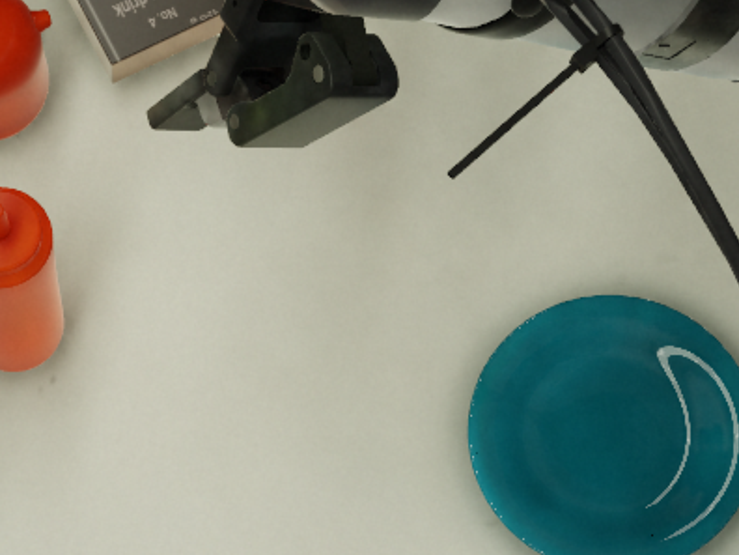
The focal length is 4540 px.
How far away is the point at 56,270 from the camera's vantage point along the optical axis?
1.58 meters

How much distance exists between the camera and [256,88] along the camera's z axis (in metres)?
1.45

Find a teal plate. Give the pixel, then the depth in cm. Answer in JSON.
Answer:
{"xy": [652, 473], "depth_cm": 156.3}

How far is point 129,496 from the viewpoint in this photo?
155.8cm

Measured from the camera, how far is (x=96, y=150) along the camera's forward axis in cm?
159.3

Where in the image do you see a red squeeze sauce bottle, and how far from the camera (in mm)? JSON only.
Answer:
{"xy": [17, 249], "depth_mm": 1482}

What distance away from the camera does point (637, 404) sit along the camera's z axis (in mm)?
1571

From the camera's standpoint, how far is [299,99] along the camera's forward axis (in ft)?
4.63

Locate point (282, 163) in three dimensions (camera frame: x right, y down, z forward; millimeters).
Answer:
(-30, -40, 1595)

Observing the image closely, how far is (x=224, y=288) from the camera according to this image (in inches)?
62.23

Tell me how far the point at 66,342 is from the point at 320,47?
213 mm

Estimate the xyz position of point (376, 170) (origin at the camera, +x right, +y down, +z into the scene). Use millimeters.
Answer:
(2, -37, 1596)

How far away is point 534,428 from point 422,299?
0.06 m

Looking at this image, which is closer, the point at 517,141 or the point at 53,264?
the point at 53,264

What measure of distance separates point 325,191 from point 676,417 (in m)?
0.15

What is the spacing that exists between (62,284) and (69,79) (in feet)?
0.25

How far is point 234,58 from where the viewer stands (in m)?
1.44
